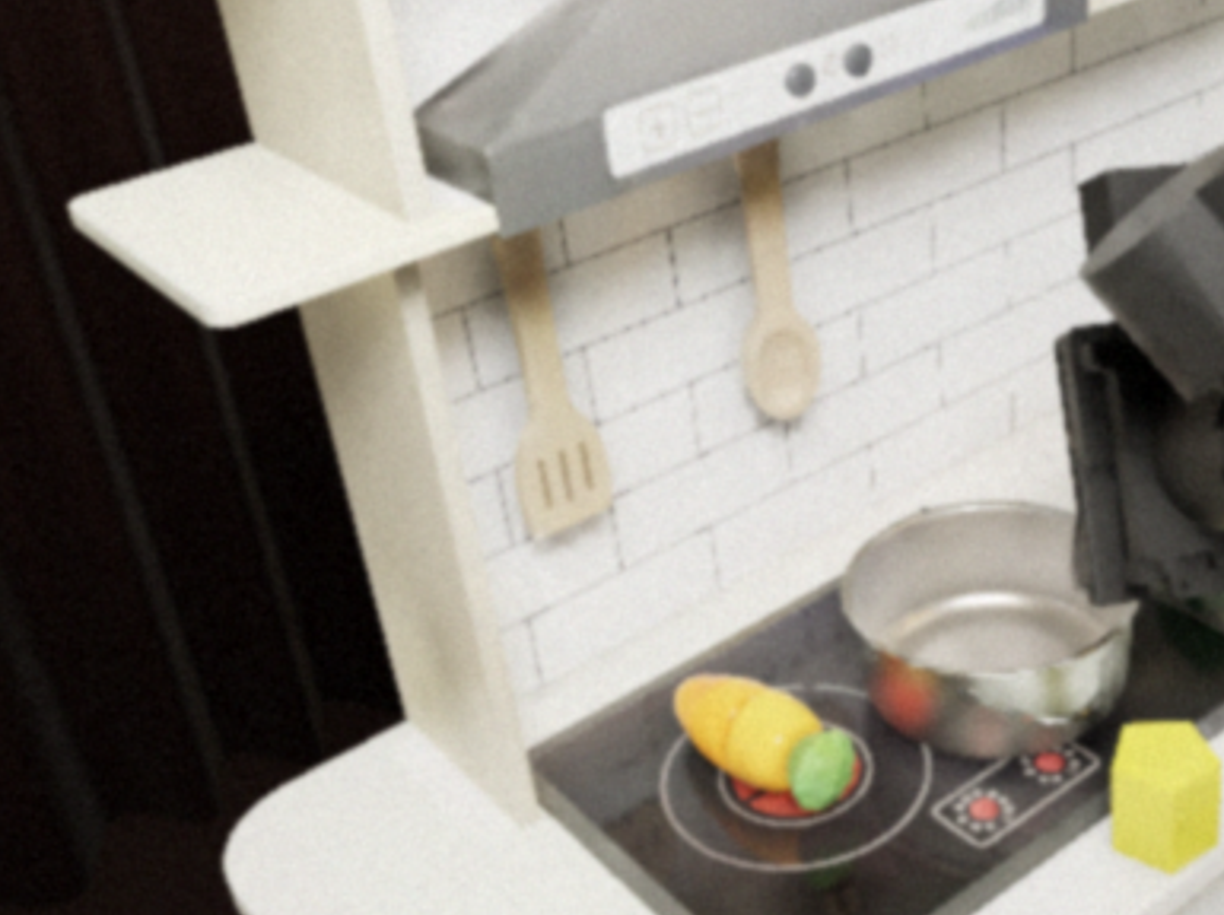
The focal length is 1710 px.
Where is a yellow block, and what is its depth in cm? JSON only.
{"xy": [1174, 818], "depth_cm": 60.9}
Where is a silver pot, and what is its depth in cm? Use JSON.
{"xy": [968, 589], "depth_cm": 76.1}
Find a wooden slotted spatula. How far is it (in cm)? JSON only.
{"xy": [580, 478], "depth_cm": 69.9}
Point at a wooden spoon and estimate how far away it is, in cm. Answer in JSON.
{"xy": [786, 392], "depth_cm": 76.0}
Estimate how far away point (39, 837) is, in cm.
139.7
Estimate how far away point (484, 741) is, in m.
0.666
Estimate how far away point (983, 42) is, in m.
0.650
